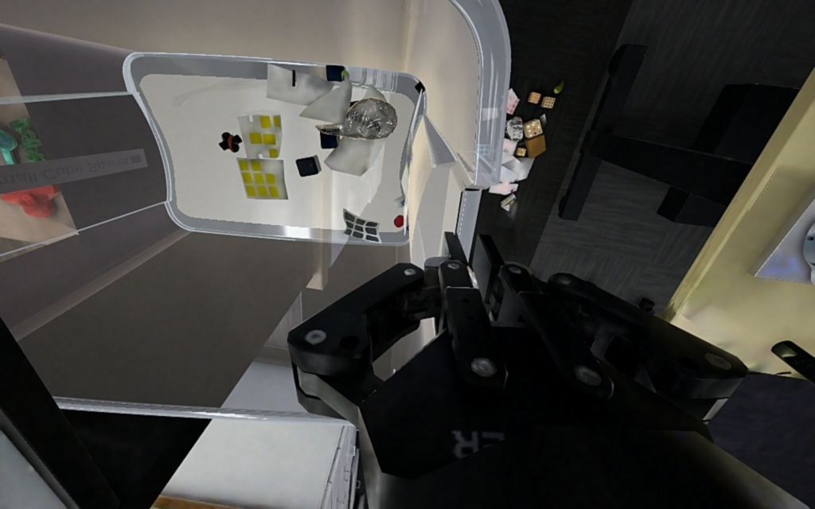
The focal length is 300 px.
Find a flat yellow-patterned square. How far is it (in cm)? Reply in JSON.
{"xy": [261, 173], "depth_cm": 42.6}
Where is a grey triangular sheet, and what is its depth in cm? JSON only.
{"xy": [335, 113], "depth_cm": 36.2}
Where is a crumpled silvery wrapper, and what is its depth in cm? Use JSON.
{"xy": [360, 115], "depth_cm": 36.3}
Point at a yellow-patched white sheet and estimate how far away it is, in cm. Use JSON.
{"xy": [255, 132], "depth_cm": 39.9}
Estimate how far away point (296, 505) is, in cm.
120.9
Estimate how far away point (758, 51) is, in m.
1.021
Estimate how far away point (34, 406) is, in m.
0.149
